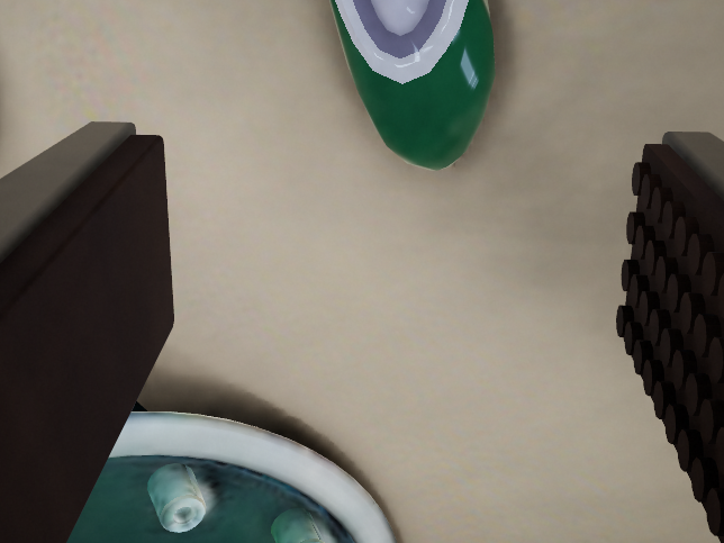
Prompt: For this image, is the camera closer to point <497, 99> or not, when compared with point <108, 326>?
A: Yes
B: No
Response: B

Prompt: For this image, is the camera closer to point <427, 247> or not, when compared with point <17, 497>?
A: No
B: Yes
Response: A

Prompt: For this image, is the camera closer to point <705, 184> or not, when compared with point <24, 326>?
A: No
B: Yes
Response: A

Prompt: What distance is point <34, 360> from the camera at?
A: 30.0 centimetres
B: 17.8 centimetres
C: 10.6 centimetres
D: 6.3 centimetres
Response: D

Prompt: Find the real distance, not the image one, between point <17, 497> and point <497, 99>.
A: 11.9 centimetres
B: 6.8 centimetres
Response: A

